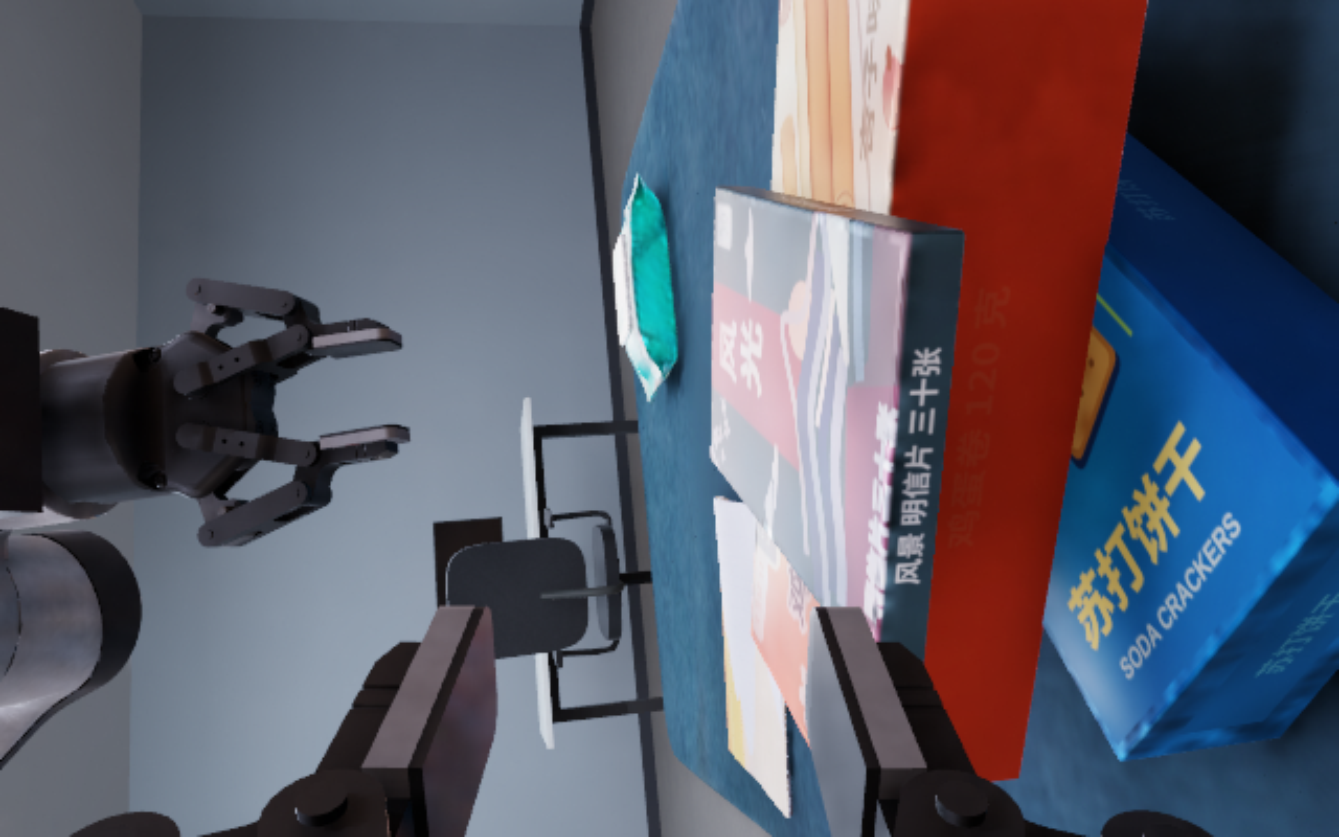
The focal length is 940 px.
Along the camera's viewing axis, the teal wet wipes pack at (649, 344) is 91.9cm out.
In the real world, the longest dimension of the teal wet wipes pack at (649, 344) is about 21.1cm.
